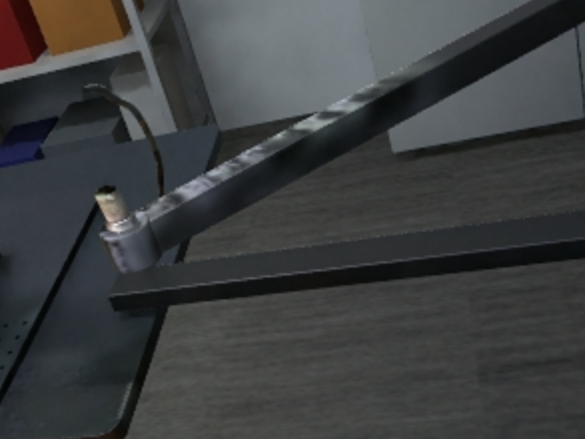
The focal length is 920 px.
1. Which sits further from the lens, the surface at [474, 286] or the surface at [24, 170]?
The surface at [474, 286].
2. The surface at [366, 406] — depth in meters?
Around 2.01 metres.
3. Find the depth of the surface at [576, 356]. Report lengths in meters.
Around 1.99 metres.
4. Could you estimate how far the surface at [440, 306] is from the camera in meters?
Around 2.24 metres.
